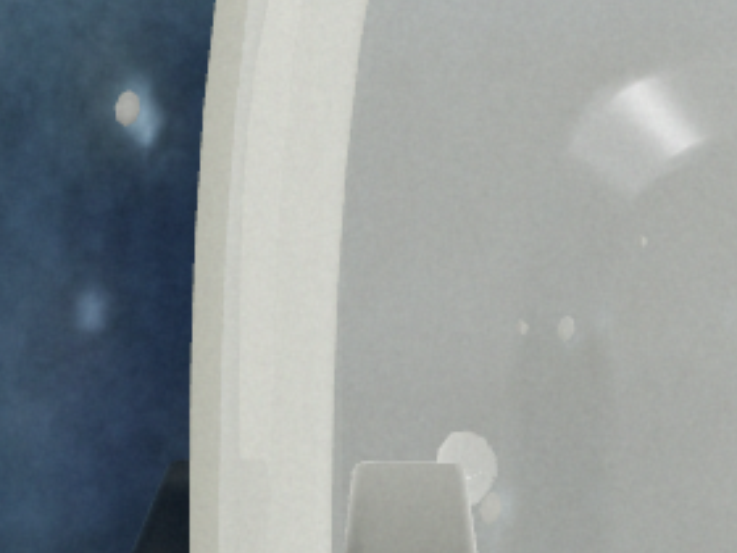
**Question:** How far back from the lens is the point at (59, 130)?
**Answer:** 18.9 centimeters

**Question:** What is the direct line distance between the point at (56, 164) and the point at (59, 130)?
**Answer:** 0.3 centimeters

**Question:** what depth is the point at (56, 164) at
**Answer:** 19.0 centimeters

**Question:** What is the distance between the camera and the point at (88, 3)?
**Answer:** 18.8 centimeters

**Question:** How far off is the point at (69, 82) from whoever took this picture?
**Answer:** 18.9 centimeters

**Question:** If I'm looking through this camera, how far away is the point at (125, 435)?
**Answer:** 19.7 centimeters

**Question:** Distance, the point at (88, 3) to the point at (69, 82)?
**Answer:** 0.8 centimeters

